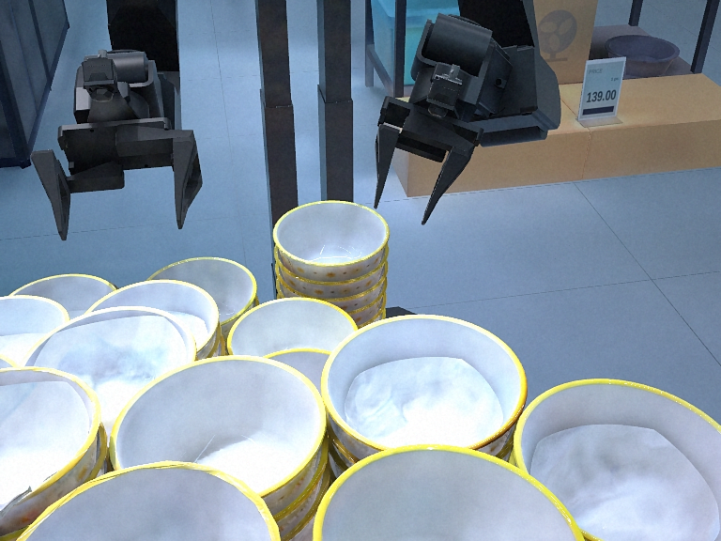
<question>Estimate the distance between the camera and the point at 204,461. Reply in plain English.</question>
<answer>Roughly 50.9 centimetres from the viewpoint.</answer>
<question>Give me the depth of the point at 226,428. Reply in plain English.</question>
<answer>The camera is 51.9 centimetres from the point at 226,428.</answer>
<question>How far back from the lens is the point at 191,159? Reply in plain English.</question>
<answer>About 75.4 centimetres from the camera.</answer>
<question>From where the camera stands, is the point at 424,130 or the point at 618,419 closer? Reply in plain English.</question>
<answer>It looks like the point at 618,419 is nearer.</answer>
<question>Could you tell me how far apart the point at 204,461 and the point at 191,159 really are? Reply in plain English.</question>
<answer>Somewhere around 33.5 centimetres.</answer>
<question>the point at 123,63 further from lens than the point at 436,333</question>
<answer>yes</answer>
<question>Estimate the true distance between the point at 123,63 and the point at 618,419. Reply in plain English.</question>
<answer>58.1 centimetres or so.</answer>
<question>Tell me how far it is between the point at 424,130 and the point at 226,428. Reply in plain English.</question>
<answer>It's about 38.9 centimetres.</answer>
